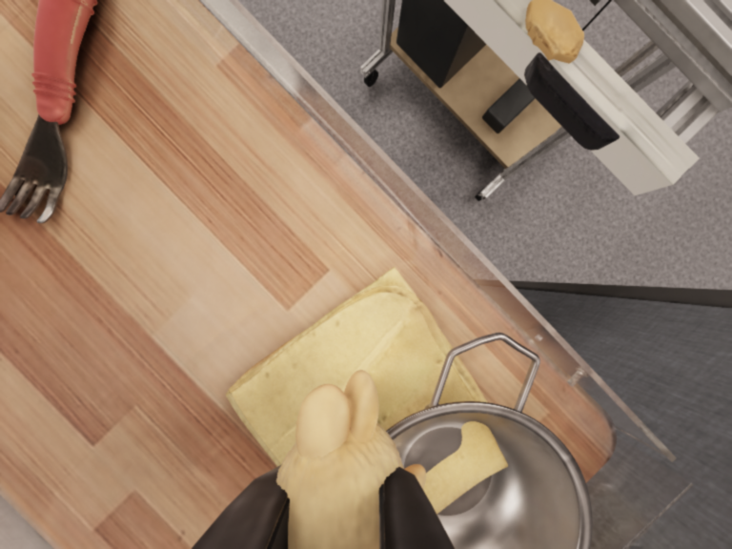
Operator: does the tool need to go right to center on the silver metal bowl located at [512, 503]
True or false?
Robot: true
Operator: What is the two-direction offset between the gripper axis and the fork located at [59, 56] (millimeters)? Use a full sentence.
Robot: The sideways and vertical offset from the gripper's axis to the fork located at [59, 56] is 137 millimeters to the left and 167 millimeters up.
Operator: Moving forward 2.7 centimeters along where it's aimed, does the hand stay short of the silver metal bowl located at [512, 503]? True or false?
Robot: true
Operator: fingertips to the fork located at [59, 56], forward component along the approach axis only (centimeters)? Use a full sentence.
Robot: In the pointing direction, the distance still to close between the jaws and the fork located at [59, 56] is 4.8 centimeters.
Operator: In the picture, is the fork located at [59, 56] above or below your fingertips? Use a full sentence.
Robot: In the picture, the fork located at [59, 56] is above the fingertips.
